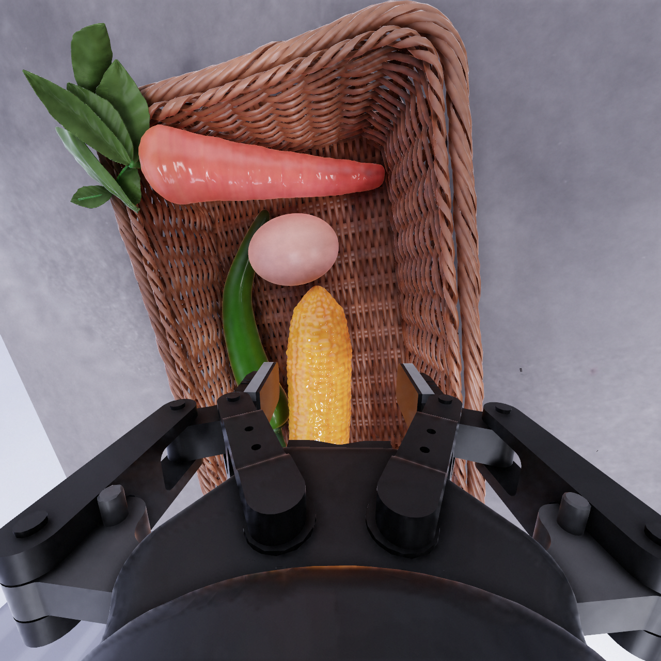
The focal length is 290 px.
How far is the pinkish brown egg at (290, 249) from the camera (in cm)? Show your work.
Actual span ≈ 5.5 cm
Opposite edges: (248, 249), (338, 249)
Span in pixels = 338 - 248 = 90 px
Distance from the camera = focal length × actual span / span in pixels = 290 × 5.5 / 90 = 17.7 cm
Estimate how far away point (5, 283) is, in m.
0.290
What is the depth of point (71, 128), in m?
0.136
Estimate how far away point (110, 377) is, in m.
0.291
